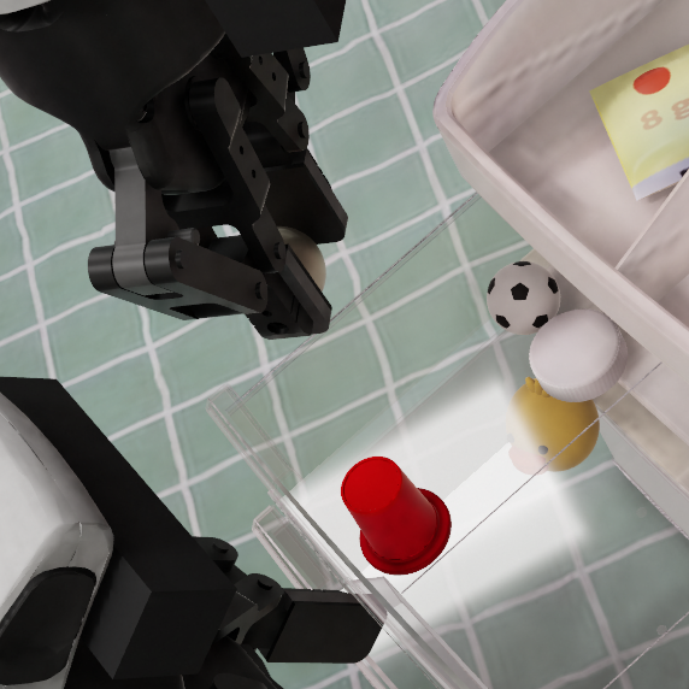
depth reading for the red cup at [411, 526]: 676 mm
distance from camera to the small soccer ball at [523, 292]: 705 mm
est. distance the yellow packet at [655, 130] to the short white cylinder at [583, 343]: 77 mm
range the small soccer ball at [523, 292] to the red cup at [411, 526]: 87 mm
